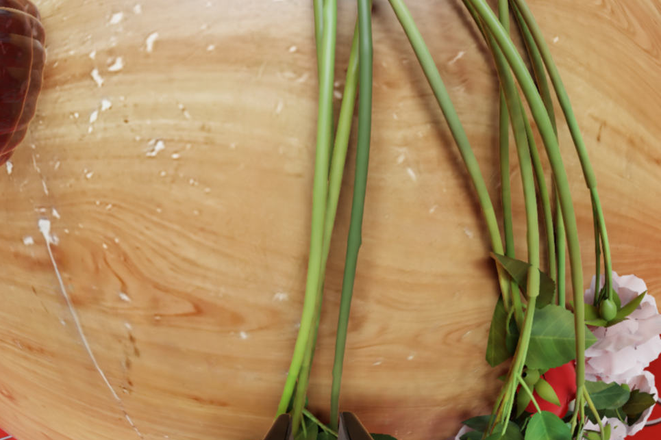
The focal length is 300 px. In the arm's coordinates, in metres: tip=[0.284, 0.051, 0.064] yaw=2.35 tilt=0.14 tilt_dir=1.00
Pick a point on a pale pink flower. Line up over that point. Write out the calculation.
Pale pink flower: at (629, 309)
Spot straight below the gripper: (312, 350)
Offset right in the image: about 0.170 m
Offset up in the image: about 0.021 m
Image right, in the arm's axes = (cos(yaw), sin(yaw)) = (cos(2.35), sin(2.35)) = (-0.703, 0.711)
Image up, in the arm's axes = (-sin(yaw), cos(yaw)) = (-0.711, -0.703)
Move = offset right * image right + offset up * image up = 0.170 * (-0.703, 0.711) + 0.021 * (-0.711, -0.703) = (-0.134, 0.106) m
Target = tip + move = (0.284, 0.051) + (-0.134, 0.106) = (0.150, 0.157) m
Length of the move = sqrt((-0.134)^2 + 0.106^2) = 0.171 m
Lined up to begin with (within 0.02 m)? 0.171 >= 0.02, so no
